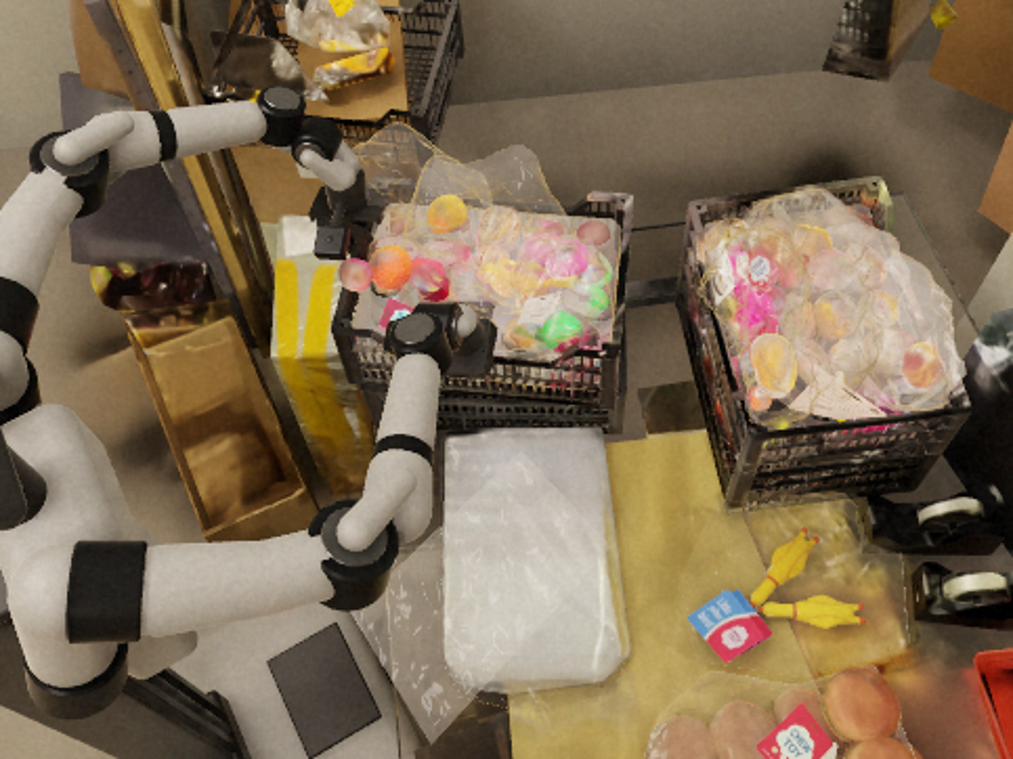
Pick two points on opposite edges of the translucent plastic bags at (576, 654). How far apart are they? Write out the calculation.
Actual size ≈ 12.9 cm
Edge pixels: (541, 622), (614, 689)
Size in pixels = √((614 − 541)² + (689 − 622)²) = 99 px
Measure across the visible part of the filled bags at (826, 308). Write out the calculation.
Actual size ≈ 27.5 cm
Edge pixels: (723, 329), (939, 285)
Size in pixels = √((939 − 723)² + (329 − 285)²) = 220 px
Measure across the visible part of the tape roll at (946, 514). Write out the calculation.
Actual size ≈ 8.2 cm
Edge pixels: (919, 519), (983, 510)
Size in pixels = √((983 − 919)² + (519 − 510)²) = 65 px
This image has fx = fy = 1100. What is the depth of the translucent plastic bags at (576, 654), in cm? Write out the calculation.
Depth = focal length × actual size / size in pixels = 1100 × 12.9 / 99 = 143.3 cm
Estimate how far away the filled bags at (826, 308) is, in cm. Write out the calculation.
Depth = focal length × actual size / size in pixels = 1100 × 27.5 / 220 = 137.5 cm
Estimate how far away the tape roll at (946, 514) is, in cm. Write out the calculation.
Depth = focal length × actual size / size in pixels = 1100 × 8.2 / 65 = 138.8 cm
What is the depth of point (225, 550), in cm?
100.0
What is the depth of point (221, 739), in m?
1.841
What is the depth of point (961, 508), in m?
1.469
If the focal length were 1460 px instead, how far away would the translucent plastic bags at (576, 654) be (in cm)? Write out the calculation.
Depth = focal length × actual size / size in pixels = 1460 × 12.9 / 99 = 190.2 cm
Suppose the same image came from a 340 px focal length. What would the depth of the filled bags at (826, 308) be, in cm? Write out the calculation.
Depth = focal length × actual size / size in pixels = 340 × 27.5 / 220 = 42.5 cm
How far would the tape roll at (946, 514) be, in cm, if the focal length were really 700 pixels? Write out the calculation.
Depth = focal length × actual size / size in pixels = 700 × 8.2 / 65 = 88.3 cm
